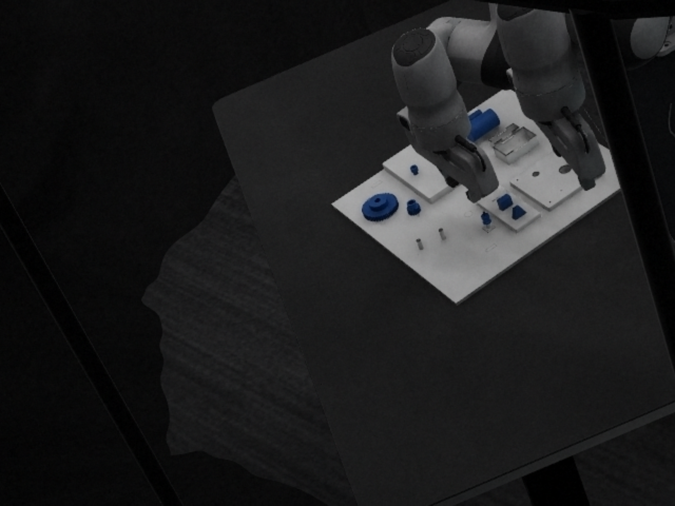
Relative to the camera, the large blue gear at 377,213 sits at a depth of 304 centimeters.
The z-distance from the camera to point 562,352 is 268 centimeters.
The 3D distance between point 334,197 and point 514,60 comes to 83 centimeters.
